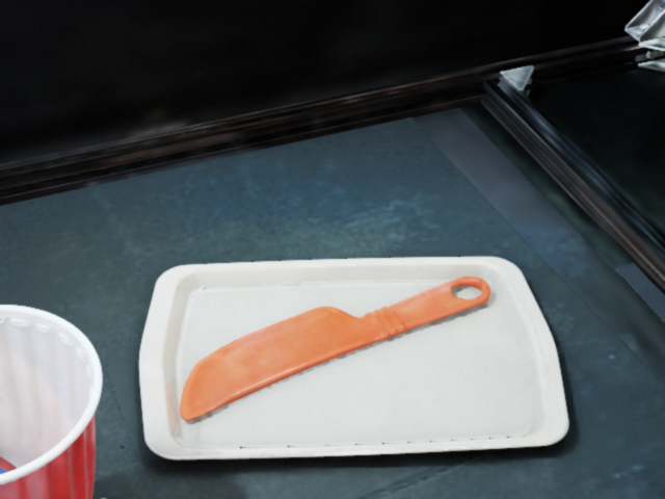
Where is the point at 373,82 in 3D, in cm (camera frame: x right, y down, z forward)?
(3.0, -12.3, 82.4)

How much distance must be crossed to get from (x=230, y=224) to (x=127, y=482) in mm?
212

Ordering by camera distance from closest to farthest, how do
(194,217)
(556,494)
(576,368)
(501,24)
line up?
1. (556,494)
2. (576,368)
3. (194,217)
4. (501,24)

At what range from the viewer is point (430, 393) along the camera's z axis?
60.1cm

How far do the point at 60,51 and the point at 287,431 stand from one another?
29.1 centimetres

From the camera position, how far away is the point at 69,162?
2.391 feet

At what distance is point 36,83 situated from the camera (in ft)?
2.32

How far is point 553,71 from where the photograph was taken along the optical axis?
848 millimetres

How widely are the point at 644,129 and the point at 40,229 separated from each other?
0.43 meters

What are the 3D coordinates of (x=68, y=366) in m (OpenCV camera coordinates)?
(-0.115, 0.051, 0.487)

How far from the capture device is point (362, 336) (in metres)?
0.63

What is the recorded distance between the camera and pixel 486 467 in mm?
567

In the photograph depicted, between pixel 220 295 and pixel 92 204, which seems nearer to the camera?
pixel 220 295

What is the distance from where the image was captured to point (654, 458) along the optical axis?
1.884 ft

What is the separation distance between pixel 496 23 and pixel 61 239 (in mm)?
359

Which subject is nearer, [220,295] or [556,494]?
[556,494]

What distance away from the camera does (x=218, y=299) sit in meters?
0.66
